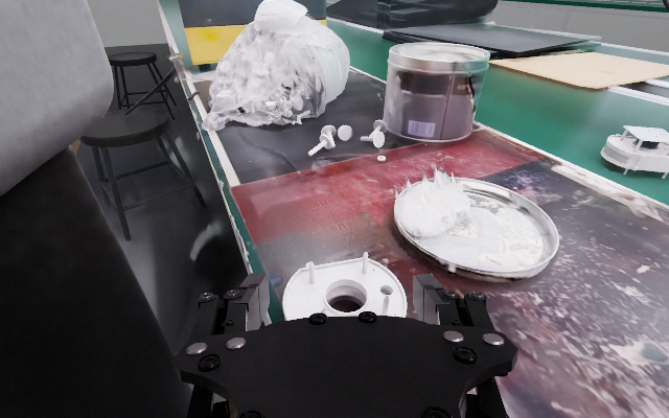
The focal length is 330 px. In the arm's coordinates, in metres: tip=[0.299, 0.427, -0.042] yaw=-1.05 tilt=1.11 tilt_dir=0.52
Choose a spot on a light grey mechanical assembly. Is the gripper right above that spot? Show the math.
Light grey mechanical assembly: at (656, 135)
Spot straight below the gripper: (340, 327)
Offset right in the picture ≈ 0.371 m
Offset up in the picture ≈ 0.252 m
Picture right, in the arm's axes = (cos(yaw), sin(yaw)) = (cos(-1.05), sin(-1.05)) = (0.498, -0.867)
Picture up, in the arm's axes = (-sin(yaw), cos(yaw)) = (0.867, 0.498)
Move = offset right · picture right + offset up · picture up = 0.371 · (0.498, -0.867) + 0.252 · (0.867, 0.498) = (0.403, -0.196) m
New position = tip + move = (0.299, 0.427) + (0.403, -0.196) = (0.702, 0.231) m
Distance to move = √(0.403² + (-0.196)²) = 0.448 m
Lined up (within 0.02 m)? 0.448 ≥ 0.02, so no
